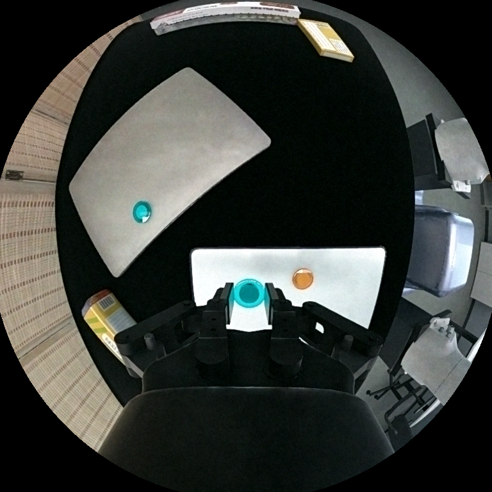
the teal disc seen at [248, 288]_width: 2.7 centimetres
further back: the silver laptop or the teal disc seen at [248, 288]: The silver laptop
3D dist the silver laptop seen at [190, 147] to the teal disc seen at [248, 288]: 18.4 centimetres
